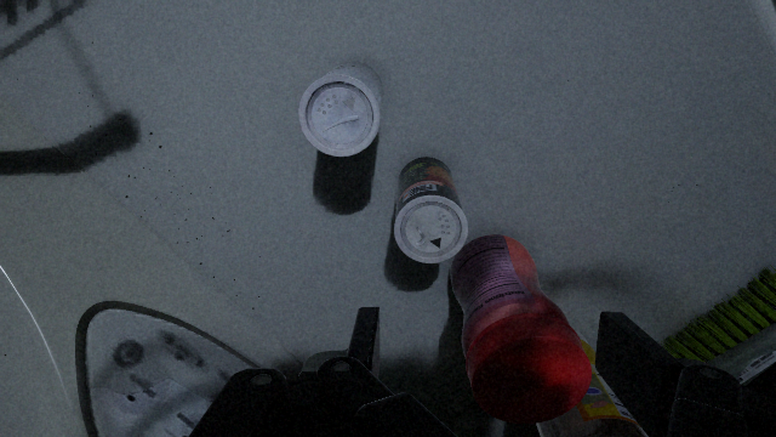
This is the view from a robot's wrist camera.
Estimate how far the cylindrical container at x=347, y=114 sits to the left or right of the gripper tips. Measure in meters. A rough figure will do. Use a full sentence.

In the left-right direction, the cylindrical container at x=347, y=114 is displaced from the claw by 0.06 meters left.

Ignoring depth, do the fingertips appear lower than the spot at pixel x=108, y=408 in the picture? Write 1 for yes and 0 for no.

0.

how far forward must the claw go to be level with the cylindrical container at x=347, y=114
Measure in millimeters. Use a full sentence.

Moving straight along its axis, the tool tip reaches the level of the cylindrical container at x=347, y=114 after 88 millimeters.

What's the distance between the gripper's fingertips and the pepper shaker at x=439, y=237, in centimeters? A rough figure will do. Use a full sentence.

Distance from the claw tips to the pepper shaker at x=439, y=237 is estimated at 10 centimeters.

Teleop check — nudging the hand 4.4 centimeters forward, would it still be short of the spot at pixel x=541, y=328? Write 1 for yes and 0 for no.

1

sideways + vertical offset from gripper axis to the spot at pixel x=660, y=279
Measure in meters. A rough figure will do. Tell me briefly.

Shift 0.18 meters right and 0.06 meters down.

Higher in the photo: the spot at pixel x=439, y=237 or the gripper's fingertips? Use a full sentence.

The spot at pixel x=439, y=237 is higher in the photo.

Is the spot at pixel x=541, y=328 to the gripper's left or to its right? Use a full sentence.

In this image, the spot at pixel x=541, y=328 sits on the gripper's right.

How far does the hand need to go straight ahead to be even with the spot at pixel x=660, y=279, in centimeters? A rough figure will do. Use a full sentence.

Moving straight along its axis, the tool tip reaches the level of the spot at pixel x=660, y=279 after 21 centimeters.

